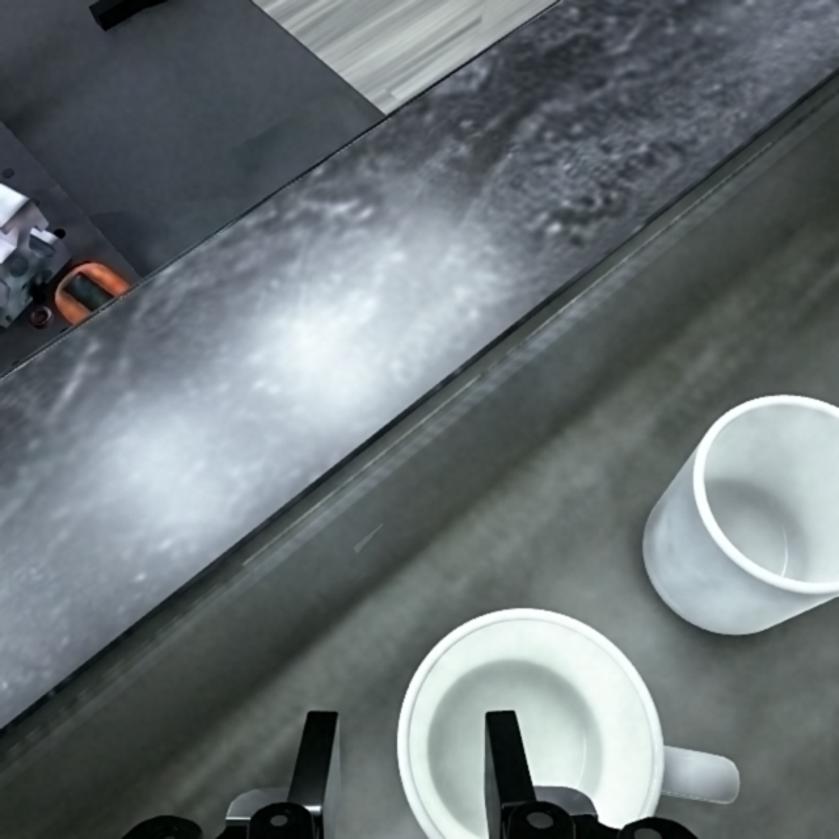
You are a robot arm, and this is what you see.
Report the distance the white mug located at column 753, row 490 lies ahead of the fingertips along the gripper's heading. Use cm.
Approx. 15.7 cm.
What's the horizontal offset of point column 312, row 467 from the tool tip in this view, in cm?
Probably 2.6 cm left.
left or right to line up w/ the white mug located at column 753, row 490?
Easy: right.
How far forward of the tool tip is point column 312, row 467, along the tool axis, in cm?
3.2 cm in the pointing direction.
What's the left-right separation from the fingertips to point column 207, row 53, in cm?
About 11.6 cm left.
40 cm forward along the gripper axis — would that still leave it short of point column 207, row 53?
No
